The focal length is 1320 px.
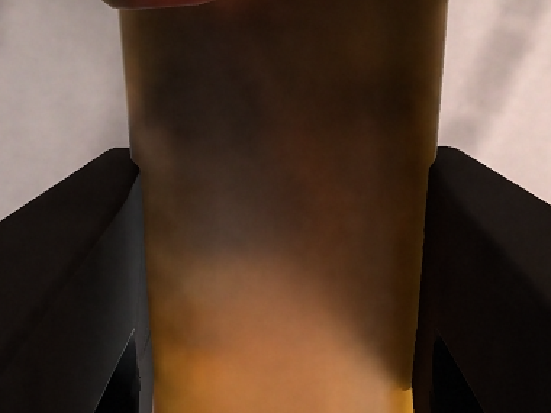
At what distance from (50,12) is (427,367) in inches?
2.69

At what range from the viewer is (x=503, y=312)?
64 millimetres

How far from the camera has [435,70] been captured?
83 millimetres

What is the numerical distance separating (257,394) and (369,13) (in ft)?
0.10

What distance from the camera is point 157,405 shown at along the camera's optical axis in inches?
3.90

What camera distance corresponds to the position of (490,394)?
0.223ft

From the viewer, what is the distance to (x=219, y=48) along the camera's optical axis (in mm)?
80

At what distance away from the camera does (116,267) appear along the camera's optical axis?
0.07m

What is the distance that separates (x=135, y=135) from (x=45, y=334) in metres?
0.03

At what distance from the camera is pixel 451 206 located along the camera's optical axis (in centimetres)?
7.7

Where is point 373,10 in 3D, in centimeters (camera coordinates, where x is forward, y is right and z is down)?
(7.8, 0.6, -1.2)

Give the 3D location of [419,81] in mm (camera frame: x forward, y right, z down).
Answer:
(82, 9, -8)

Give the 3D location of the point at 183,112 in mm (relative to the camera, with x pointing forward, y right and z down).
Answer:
(82, -6, -6)

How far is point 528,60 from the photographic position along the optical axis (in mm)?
144

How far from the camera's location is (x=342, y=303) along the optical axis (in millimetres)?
91
